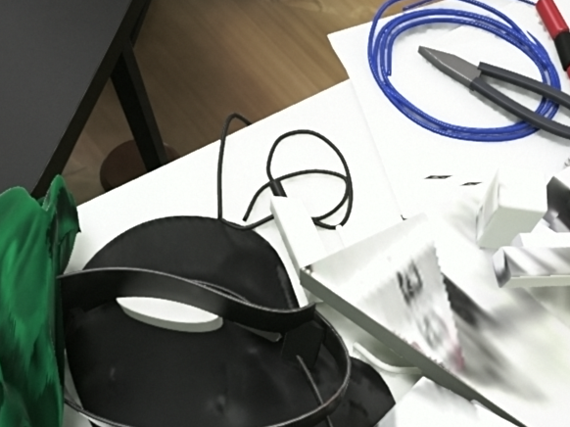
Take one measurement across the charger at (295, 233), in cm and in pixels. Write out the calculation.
Physical size: about 3.2 cm
Opposite edges: (282, 239), (314, 226)
Size in pixels = sqrt((314 - 282)^2 + (239 - 226)^2) = 35 px
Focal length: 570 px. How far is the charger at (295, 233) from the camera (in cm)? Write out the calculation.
Depth = focal length * physical size / size in pixels = 570 * 3.2 / 35 = 52.1 cm
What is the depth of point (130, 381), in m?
0.464
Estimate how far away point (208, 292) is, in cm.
42.4
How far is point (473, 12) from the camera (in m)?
0.703
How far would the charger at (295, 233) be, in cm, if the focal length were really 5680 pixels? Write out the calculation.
Depth = focal length * physical size / size in pixels = 5680 * 3.2 / 35 = 519.3 cm
